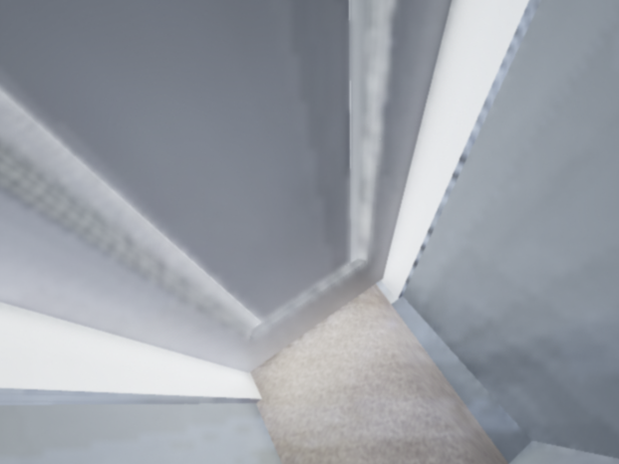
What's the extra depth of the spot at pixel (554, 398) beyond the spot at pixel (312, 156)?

16.3 centimetres

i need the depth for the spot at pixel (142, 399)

31.3 centimetres

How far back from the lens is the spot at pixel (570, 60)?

21.2 centimetres

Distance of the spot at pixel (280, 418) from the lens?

67.3 centimetres

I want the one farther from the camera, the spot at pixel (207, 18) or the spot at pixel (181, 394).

The spot at pixel (181, 394)

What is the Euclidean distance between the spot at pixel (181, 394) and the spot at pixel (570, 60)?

55.3 centimetres

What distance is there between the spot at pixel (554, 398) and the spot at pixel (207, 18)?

68.6 centimetres

